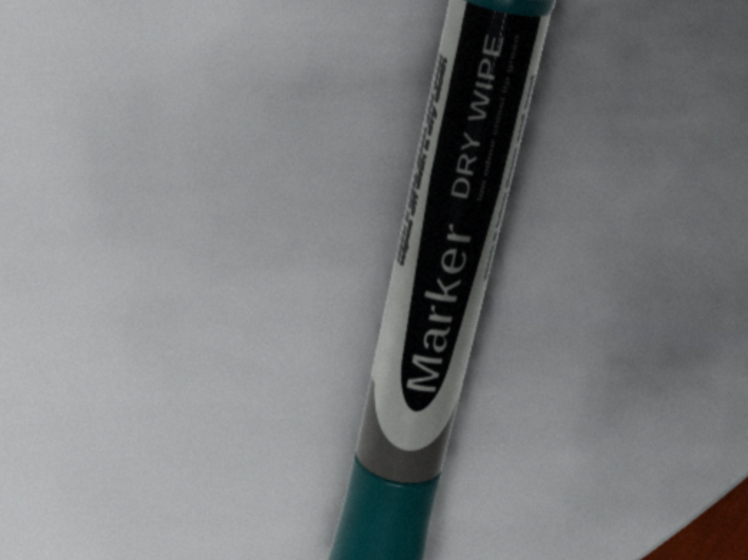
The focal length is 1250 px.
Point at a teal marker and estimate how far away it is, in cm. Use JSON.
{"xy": [499, 65], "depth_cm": 18.7}
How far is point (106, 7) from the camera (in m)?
0.197
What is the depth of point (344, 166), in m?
0.211
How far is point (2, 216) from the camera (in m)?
0.213
